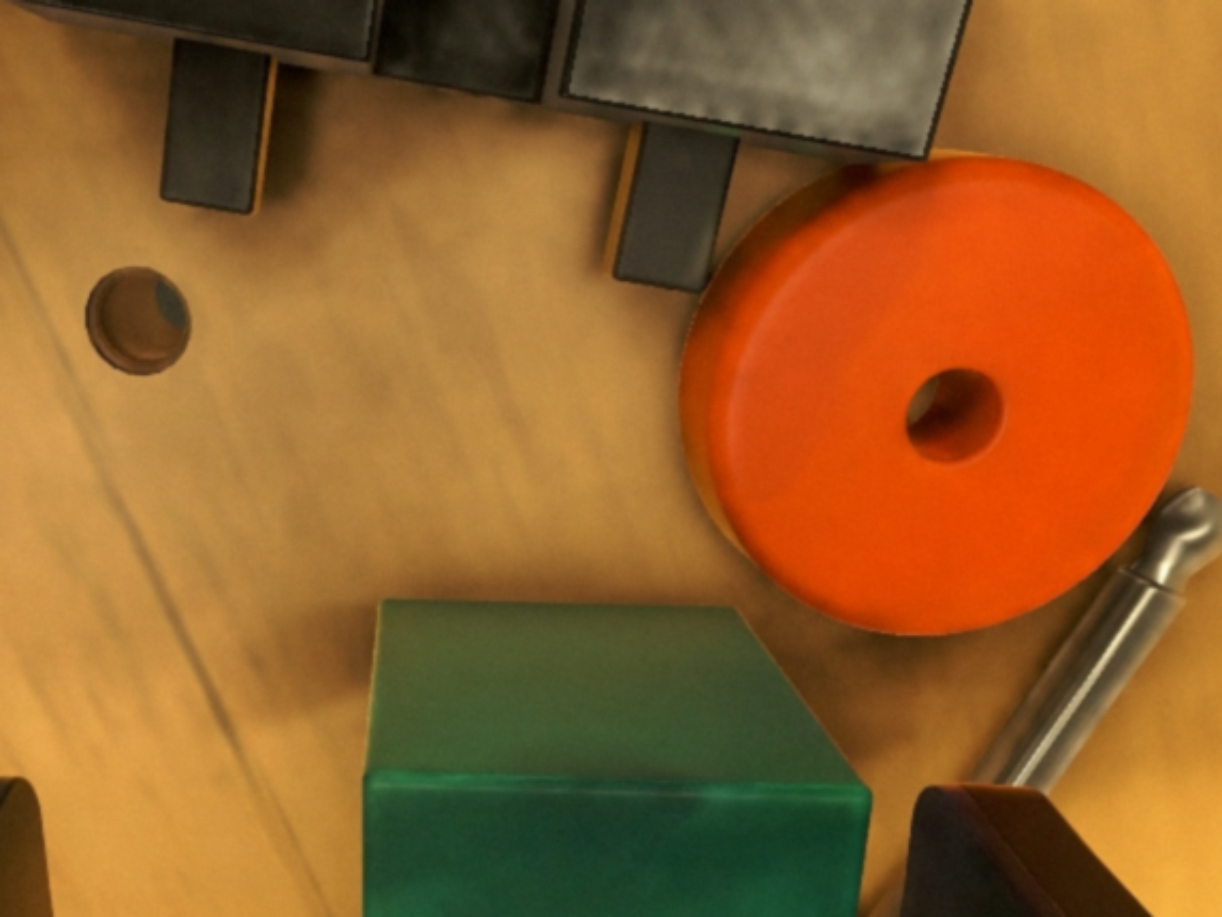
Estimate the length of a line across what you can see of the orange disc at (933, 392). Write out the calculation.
Physical span ≈ 3.8 cm
Opposite edges: (678, 392), (1192, 392)
Span in the image = 1192 - 678 = 514 px
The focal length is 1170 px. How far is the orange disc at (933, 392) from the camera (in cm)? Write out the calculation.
Distance from the camera = focal length · physical span / span in the image = 1170 · 3.8 / 514 = 8.6 cm
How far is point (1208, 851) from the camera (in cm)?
11.0
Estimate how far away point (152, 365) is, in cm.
9.9
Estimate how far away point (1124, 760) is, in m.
0.107
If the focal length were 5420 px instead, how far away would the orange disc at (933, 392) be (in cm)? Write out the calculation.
Distance from the camera = focal length · physical span / span in the image = 5420 · 3.8 / 514 = 40.1 cm
